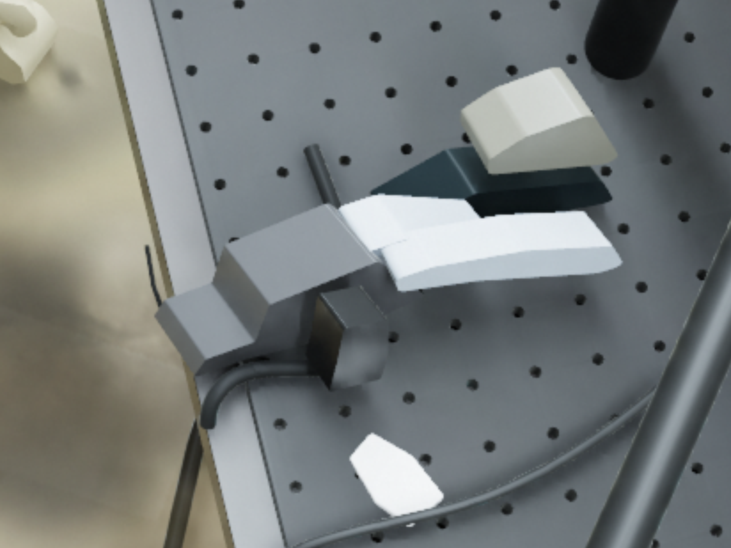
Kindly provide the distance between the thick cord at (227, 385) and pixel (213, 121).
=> Approximately 13.6 cm.
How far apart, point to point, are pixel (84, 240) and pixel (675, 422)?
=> roughly 125.3 cm
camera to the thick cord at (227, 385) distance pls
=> Close to 116.1 cm.
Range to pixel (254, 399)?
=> Its depth is about 117.2 cm.
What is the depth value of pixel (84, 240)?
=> Looks like 199.8 cm.
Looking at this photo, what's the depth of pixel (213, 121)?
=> Looks like 122.1 cm.
